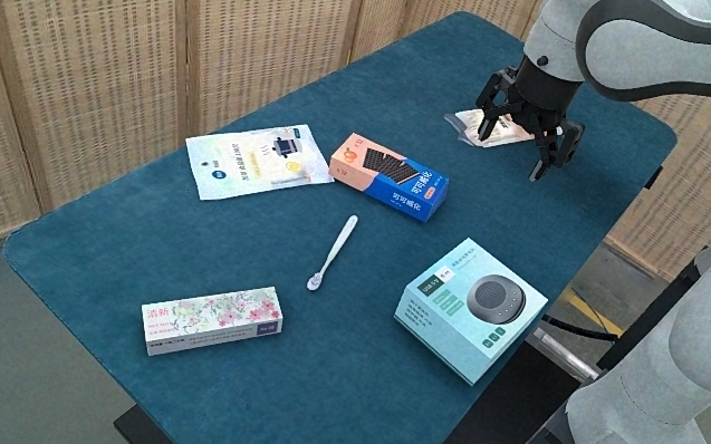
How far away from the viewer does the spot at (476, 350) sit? 902 mm.
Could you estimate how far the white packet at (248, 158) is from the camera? 1183 mm.
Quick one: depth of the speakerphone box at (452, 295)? 954 mm.
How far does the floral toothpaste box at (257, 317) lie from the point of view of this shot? 928 mm.
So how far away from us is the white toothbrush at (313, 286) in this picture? 1018 mm.
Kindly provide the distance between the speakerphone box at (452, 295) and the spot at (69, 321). 573 mm.
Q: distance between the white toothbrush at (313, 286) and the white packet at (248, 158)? 313 mm.
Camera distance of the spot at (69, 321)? 905 mm.
